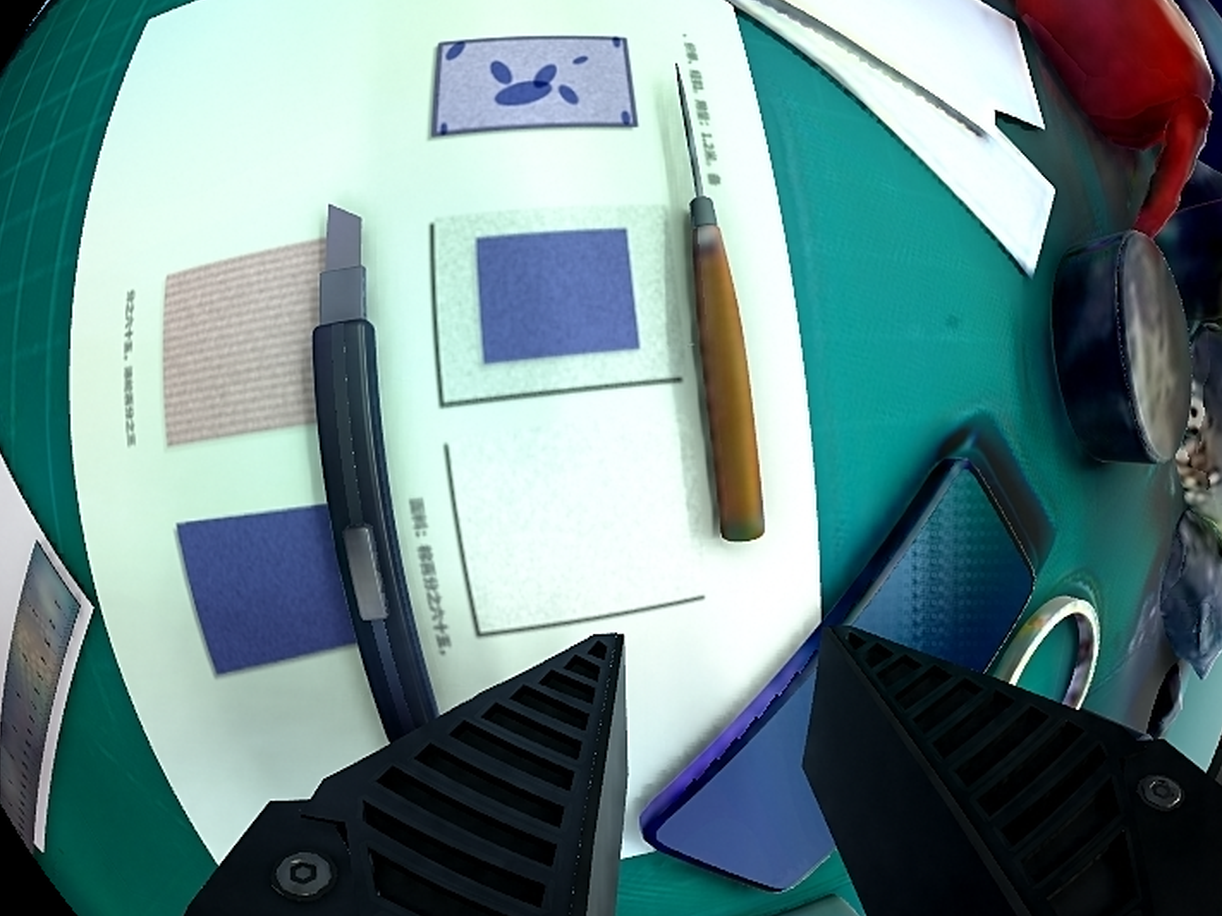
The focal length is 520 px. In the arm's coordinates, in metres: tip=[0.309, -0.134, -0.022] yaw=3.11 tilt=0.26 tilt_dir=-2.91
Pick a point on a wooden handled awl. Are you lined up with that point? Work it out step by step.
Wooden handled awl: at (736, 509)
Going straight down, the gripper lands at: (638, 599)
Offset right in the picture: about 0.021 m
Offset up in the picture: about 0.024 m
Picture right, in the arm's axes = (cos(yaw), sin(yaw)) = (cos(3.11), sin(3.11)) = (-1.000, 0.032)
Picture up, in the arm's axes = (-sin(yaw), cos(yaw)) = (-0.032, -1.000)
Move = offset right * picture right + offset up * picture up = 0.021 * (-1.000, 0.032) + 0.024 * (-0.032, -1.000) = (-0.022, -0.023) m
New position = tip + move = (0.309, -0.134) + (-0.022, -0.023) = (0.287, -0.157) m
Distance to move = sqrt((-0.022)^2 + (-0.023)^2) = 0.032 m
Lined up (within 0.02 m)? 0.032 >= 0.02, so no
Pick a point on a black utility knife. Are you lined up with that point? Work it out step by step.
Black utility knife: at (349, 365)
Going straight down, the gripper lands at: (638, 599)
Offset right in the picture: about -0.066 m
Offset up in the picture: about 0.057 m
Picture right, in the arm's axes = (cos(yaw), sin(yaw)) = (cos(3.11), sin(3.11)) = (-1.000, 0.032)
Picture up, in the arm's axes = (-sin(yaw), cos(yaw)) = (-0.032, -1.000)
Move = offset right * picture right + offset up * picture up = -0.066 * (-1.000, 0.032) + 0.057 * (-0.032, -1.000) = (0.064, -0.059) m
New position = tip + move = (0.309, -0.134) + (0.064, -0.059) = (0.373, -0.193) m
Distance to move = sqrt(0.064^2 + (-0.059)^2) = 0.087 m
Lined up (within 0.02 m)? 0.087 >= 0.02, so no
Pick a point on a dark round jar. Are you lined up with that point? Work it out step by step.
Dark round jar: at (1109, 409)
Going straight down, the gripper lands at: (638, 599)
Offset right in the picture: about 0.186 m
Offset up in the picture: about 0.050 m
Picture right, in the arm's axes = (cos(yaw), sin(yaw)) = (cos(3.11), sin(3.11)) = (-1.000, 0.032)
Picture up, in the arm's axes = (-sin(yaw), cos(yaw)) = (-0.032, -1.000)
Move = offset right * picture right + offset up * picture up = 0.186 * (-1.000, 0.032) + 0.050 * (-0.032, -1.000) = (-0.188, -0.044) m
New position = tip + move = (0.309, -0.134) + (-0.188, -0.044) = (0.121, -0.178) m
Distance to move = sqrt((-0.188)^2 + (-0.044)^2) = 0.193 m
Lined up (within 0.02 m)? 0.193 >= 0.02, so no
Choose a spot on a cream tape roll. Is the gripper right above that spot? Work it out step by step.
Cream tape roll: at (1032, 636)
Going straight down, the gripper lands at: (638, 599)
Offset right in the picture: about 0.158 m
Offset up in the picture: about -0.040 m
Picture right, in the arm's axes = (cos(yaw), sin(yaw)) = (cos(3.11), sin(3.11)) = (-1.000, 0.032)
Picture up, in the arm's axes = (-sin(yaw), cos(yaw)) = (-0.032, -1.000)
Move = offset right * picture right + offset up * picture up = 0.158 * (-1.000, 0.032) + (-0.040) * (-0.032, -1.000) = (-0.157, 0.045) m
New position = tip + move = (0.309, -0.134) + (-0.157, 0.045) = (0.152, -0.089) m
Distance to move = sqrt((-0.157)^2 + 0.045^2) = 0.163 m
Lined up (within 0.02 m)? 0.163 >= 0.02, so no
